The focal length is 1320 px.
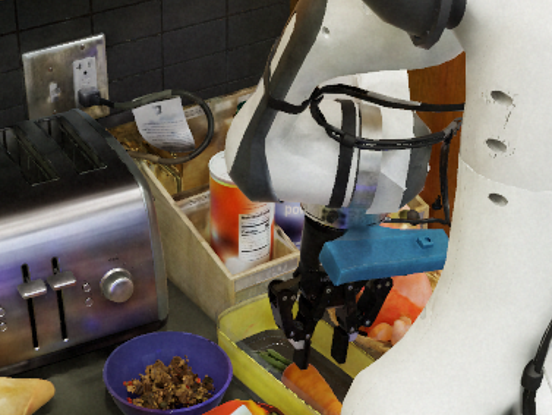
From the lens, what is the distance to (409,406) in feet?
2.766

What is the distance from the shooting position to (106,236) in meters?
1.446

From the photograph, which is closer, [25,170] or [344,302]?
[344,302]

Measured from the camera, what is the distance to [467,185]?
2.674 feet

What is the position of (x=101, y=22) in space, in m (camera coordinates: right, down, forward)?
(-0.217, -0.229, 1.653)

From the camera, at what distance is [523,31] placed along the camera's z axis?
0.760 meters

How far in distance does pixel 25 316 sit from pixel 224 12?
0.537 metres

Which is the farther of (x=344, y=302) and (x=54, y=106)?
(x=54, y=106)

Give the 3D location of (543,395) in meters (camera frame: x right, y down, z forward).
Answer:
(0.174, 0.122, 0.858)

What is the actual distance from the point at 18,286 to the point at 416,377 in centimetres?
66.4

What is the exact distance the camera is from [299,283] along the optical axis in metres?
1.338

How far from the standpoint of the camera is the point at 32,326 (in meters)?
1.443

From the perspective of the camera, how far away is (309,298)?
1.349 metres

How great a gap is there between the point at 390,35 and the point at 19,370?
662mm

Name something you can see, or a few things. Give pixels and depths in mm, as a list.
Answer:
- silver toaster [76, 260]: 1436 mm

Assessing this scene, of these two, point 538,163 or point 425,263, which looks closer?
point 538,163

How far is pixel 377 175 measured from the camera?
3.820ft

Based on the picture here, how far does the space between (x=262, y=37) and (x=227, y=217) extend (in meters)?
0.372
